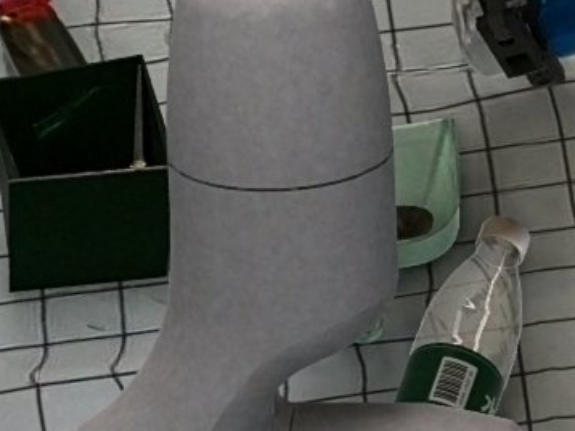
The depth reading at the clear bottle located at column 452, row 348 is 2.65 metres.
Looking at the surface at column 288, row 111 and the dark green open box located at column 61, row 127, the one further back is the dark green open box located at column 61, row 127.
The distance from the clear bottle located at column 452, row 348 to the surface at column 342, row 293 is 0.53 metres.
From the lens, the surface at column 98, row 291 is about 2.79 metres away.
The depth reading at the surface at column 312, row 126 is 2.09 metres.
